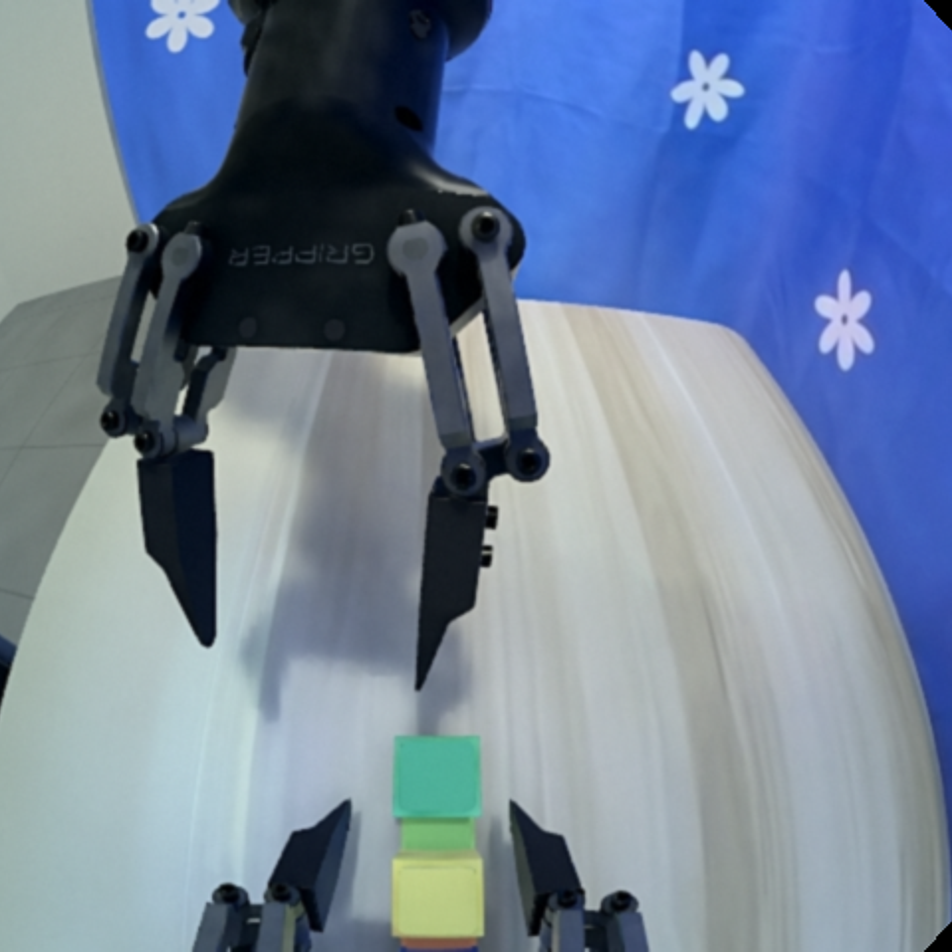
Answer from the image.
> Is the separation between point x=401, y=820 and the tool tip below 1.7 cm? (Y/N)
N
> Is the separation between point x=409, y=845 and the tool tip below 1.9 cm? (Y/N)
N
